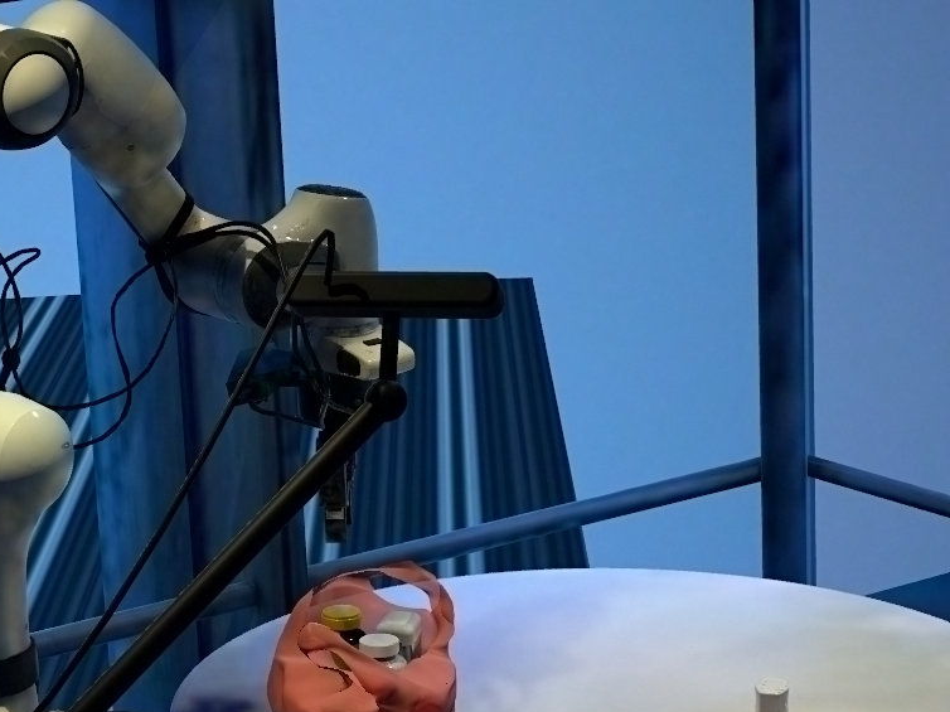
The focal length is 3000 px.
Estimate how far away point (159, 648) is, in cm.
230.7
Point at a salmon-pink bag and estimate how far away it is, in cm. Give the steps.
Pixel: (313, 696)
Edges: (272, 660), (450, 660)
Apparent span = 450 - 272 = 178 px
Physical span ≈ 18.0 cm
Distance = focal length × physical span / apparent span = 3000 × 18.0 / 178 = 303.4 cm
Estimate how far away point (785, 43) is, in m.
4.16
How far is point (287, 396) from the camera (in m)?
3.88
